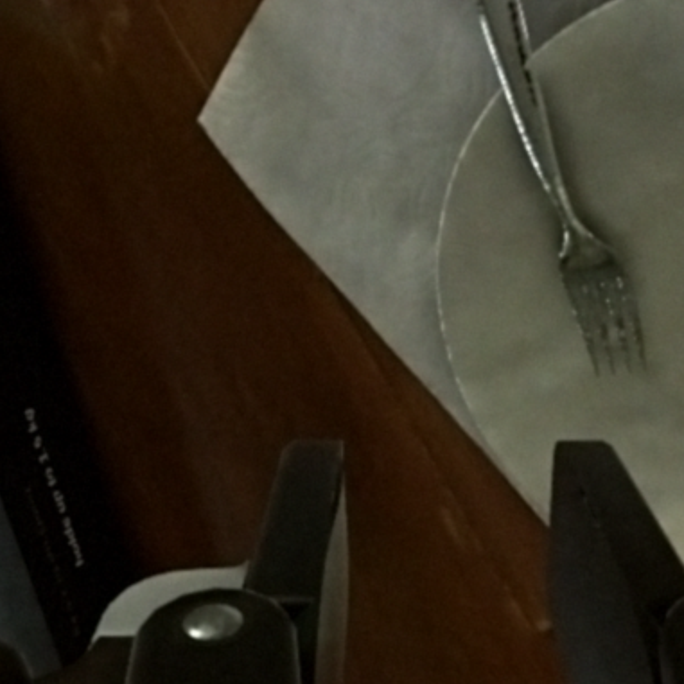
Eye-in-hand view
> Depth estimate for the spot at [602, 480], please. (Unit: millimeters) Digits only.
103
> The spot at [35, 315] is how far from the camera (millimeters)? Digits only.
585
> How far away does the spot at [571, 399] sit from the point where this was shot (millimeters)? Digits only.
387
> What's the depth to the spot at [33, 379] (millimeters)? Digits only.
585
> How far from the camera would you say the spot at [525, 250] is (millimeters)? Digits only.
373
